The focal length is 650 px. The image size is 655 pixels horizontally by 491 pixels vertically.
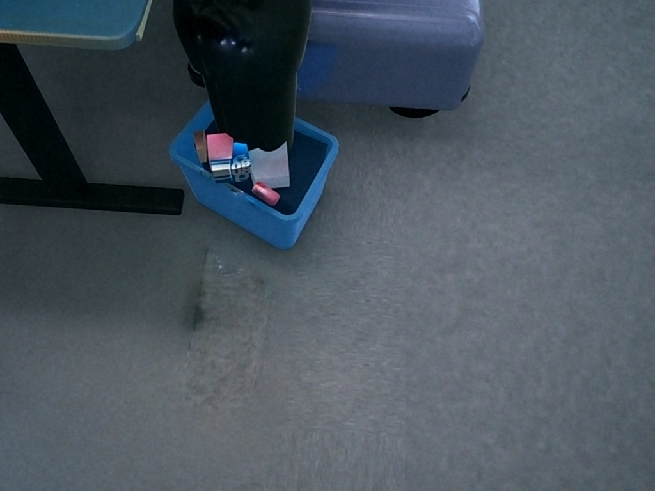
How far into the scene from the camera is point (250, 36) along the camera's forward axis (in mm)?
1292

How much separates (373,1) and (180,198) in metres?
0.673

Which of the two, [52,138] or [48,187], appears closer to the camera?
[52,138]

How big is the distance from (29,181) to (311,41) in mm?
801

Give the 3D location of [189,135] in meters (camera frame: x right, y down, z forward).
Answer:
(-0.329, -0.263, 1.563)

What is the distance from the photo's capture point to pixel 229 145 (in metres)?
1.458

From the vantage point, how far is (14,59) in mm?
1233

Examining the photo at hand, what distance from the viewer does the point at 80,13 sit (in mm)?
989

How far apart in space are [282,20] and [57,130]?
1.857ft

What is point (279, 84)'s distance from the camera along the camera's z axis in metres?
1.356

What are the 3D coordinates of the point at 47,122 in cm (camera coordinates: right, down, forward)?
(-59.8, -26.2, 139.5)

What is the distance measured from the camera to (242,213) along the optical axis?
158.1cm

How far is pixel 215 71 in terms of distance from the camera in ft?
4.423

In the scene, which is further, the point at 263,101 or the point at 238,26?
the point at 263,101

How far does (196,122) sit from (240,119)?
18.5 centimetres

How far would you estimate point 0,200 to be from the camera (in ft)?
5.404

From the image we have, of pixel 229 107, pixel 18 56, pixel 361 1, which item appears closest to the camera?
pixel 18 56
